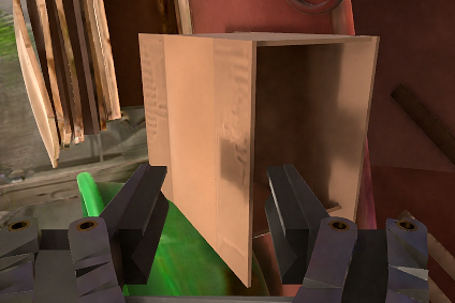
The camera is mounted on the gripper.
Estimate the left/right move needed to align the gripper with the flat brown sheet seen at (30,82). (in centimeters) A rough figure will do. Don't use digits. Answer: left twenty-one centimetres
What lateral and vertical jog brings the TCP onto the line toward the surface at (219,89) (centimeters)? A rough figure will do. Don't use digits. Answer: right zero centimetres; up four centimetres
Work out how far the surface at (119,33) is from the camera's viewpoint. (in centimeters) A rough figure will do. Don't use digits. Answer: forty centimetres
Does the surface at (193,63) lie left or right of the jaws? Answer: left
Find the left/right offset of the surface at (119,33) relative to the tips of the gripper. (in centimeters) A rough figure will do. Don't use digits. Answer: left eleven centimetres
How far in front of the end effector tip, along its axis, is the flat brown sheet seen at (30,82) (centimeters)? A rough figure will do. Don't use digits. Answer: twenty-five centimetres
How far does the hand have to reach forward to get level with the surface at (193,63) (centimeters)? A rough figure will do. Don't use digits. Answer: six centimetres
